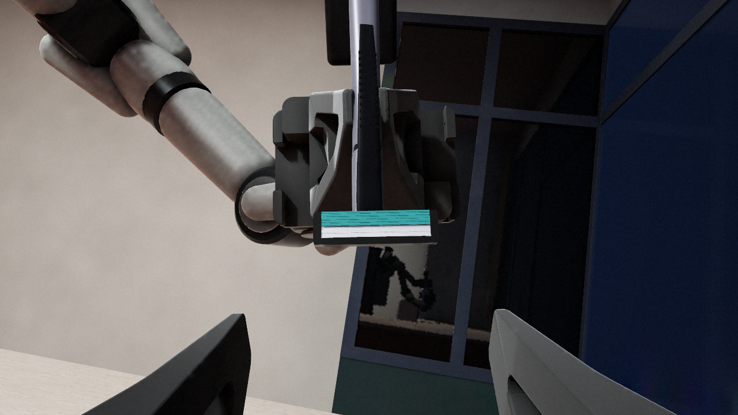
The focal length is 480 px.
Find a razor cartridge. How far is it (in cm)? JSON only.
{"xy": [360, 231], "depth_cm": 15.5}
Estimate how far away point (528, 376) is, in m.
0.087
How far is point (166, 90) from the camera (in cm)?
44.2
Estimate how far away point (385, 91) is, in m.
0.179
